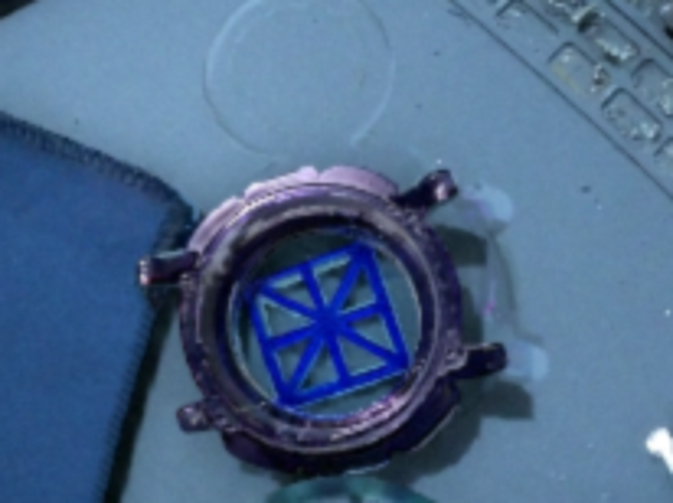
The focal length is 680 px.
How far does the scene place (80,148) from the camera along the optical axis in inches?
5.30

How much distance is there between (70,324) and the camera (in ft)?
0.428

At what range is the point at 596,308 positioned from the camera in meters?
0.123

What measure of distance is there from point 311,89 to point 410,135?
23mm

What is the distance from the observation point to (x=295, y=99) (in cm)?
13.6

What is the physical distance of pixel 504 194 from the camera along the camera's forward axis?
0.422 feet

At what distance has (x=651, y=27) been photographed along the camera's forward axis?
0.127m

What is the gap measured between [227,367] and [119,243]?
0.112ft

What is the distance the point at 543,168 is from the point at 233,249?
0.062 m

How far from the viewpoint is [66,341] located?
0.428ft

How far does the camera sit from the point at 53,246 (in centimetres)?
13.2

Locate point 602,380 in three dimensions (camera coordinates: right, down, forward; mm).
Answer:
(51, 25, 121)

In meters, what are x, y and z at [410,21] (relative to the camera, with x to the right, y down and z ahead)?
(0.015, -0.048, 0.136)

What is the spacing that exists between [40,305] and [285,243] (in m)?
0.054
